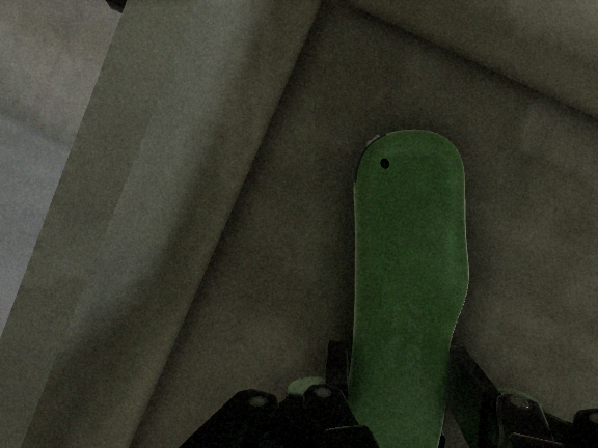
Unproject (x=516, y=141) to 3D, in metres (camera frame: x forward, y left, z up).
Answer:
(0.157, -0.087, 0.033)

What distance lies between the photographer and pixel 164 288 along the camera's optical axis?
12.4 centimetres

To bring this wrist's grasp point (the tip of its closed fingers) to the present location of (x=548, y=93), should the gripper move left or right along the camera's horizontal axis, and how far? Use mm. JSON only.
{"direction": "right", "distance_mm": 59}

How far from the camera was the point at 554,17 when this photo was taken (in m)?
0.11

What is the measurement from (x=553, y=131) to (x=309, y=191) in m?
0.10

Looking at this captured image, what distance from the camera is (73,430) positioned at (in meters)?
0.10

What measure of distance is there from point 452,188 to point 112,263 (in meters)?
0.10

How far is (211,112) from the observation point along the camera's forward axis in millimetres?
96

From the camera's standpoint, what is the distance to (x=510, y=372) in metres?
0.17

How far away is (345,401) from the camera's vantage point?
0.363 feet

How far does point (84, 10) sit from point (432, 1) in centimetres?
100.2

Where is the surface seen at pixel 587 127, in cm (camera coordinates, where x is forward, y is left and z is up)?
(15.4, -11.4, 3.8)

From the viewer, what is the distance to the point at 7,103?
92.8 centimetres

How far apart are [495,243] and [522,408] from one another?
2.79 inches

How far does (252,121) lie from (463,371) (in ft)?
0.37

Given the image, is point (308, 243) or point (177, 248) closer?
point (177, 248)

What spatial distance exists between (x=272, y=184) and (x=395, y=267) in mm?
62

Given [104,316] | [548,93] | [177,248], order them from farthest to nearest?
[548,93]
[177,248]
[104,316]

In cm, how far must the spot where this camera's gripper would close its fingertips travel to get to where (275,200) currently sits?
8.2

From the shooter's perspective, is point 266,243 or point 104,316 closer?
point 104,316

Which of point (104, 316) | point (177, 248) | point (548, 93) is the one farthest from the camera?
point (548, 93)

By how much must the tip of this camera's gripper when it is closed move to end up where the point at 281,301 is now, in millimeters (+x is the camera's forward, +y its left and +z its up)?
(11, 46, 24)

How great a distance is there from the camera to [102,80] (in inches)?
2.74

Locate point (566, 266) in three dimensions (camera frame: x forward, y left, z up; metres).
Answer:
(0.160, -0.110, -0.017)

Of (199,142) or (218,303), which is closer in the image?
(199,142)

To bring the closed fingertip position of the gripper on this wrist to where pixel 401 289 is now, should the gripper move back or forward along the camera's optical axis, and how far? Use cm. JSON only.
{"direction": "back", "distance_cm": 2.3}

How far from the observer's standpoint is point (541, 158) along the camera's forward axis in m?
0.16
